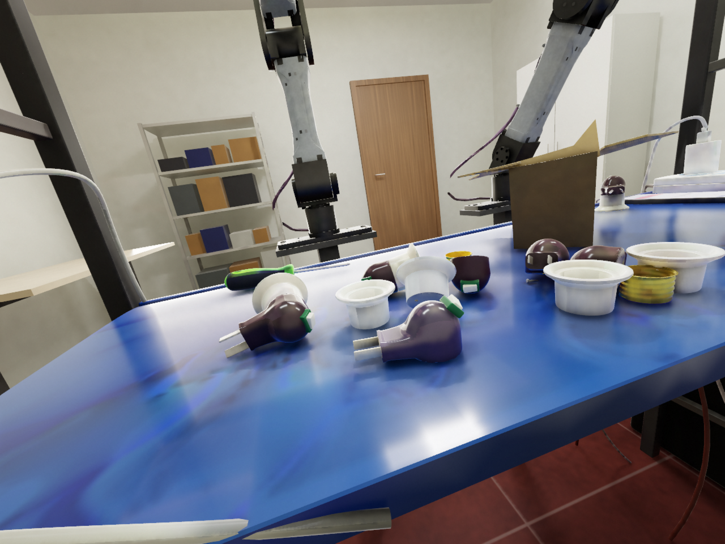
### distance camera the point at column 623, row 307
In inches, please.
7.7 inches

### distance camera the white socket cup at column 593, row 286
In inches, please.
7.1 inches

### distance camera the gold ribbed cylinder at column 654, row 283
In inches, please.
7.4 inches

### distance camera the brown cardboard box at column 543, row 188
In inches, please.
13.0 inches

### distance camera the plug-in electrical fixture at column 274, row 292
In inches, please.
9.1 inches

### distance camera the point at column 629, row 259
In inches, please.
11.0 inches

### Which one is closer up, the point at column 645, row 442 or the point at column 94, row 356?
the point at column 94, row 356

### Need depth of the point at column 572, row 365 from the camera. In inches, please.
5.9 inches

